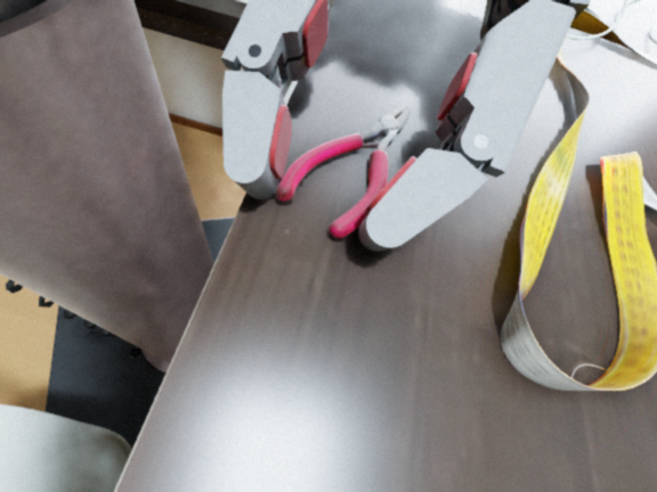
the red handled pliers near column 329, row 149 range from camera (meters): 0.183
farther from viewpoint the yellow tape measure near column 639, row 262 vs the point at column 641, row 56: point at column 641, row 56
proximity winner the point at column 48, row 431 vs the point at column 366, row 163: point at column 366, row 163
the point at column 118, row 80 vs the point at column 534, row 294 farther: point at column 534, row 294
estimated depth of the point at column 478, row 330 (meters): 0.161
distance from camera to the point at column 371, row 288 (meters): 0.160
